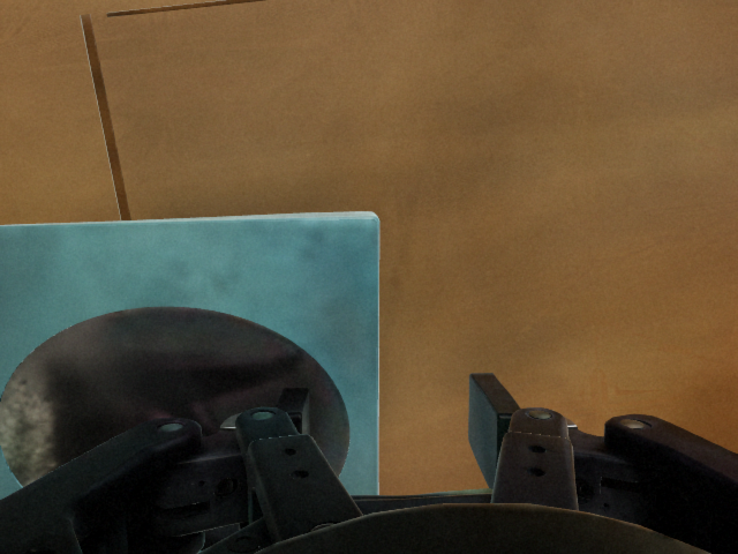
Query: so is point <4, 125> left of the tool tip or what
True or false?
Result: true
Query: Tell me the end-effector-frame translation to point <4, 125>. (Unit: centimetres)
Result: 18 cm left, 10 cm up, 11 cm forward
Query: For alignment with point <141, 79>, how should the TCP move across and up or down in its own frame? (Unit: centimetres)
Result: 11 cm left, 12 cm up
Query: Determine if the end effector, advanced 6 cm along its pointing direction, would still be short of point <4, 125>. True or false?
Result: true
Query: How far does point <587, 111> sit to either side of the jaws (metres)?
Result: 0.10 m right
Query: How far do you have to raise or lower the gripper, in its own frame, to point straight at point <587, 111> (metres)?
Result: 0.10 m up
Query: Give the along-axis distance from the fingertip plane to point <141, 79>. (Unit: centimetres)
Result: 11 cm
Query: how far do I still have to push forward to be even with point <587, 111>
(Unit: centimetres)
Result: 11 cm
